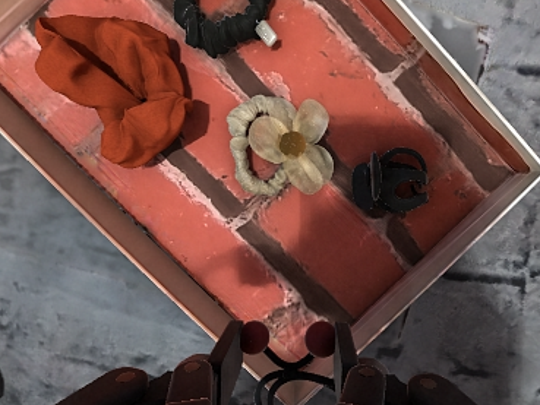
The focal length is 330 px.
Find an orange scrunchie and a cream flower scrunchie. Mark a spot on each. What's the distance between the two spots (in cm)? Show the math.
Orange scrunchie: pixel (123, 56), depth ≈ 20.8 cm
Cream flower scrunchie: pixel (274, 130), depth ≈ 22.5 cm
Gap across the image ≈ 10.2 cm
Depth gap = 22.5 - 20.8 = 1.7 cm
Straight-line distance = √(gap across the image² + depth gap²) = √(10.2² + 1.7²) = 10.3 cm
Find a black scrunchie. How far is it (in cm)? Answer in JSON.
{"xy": [185, 9], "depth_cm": 22.9}
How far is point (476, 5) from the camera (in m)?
0.249
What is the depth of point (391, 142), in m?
0.249
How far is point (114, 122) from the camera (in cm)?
20.5
